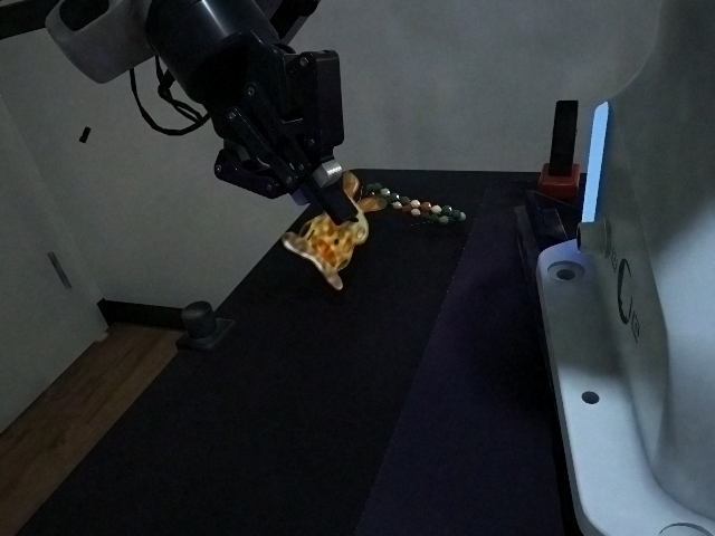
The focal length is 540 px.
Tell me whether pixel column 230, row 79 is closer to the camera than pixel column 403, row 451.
No
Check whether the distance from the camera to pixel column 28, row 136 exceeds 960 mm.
Yes
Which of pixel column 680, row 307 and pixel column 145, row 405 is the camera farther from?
pixel column 145, row 405
